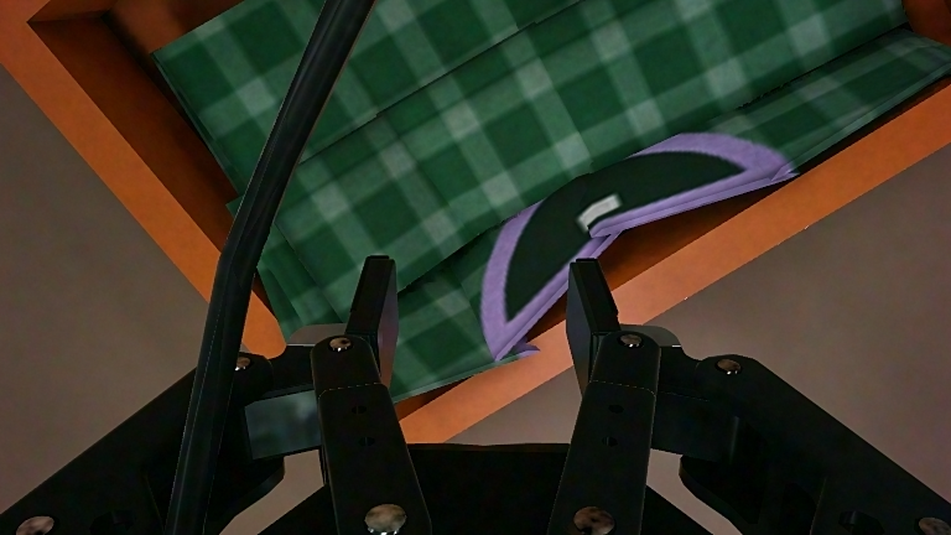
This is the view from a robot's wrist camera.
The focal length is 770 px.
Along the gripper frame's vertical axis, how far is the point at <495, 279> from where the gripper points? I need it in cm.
Down: 7.4 centimetres.
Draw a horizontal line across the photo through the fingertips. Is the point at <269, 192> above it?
Yes.
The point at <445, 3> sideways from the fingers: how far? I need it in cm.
Left: 1.6 centimetres.
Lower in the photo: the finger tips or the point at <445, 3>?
The finger tips.
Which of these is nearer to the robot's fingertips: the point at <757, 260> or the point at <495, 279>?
The point at <495, 279>.
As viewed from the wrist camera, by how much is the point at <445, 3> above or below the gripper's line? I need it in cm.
Up: 5.2 centimetres.
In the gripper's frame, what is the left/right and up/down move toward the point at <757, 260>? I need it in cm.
Right: 14.8 centimetres and down: 7.8 centimetres.
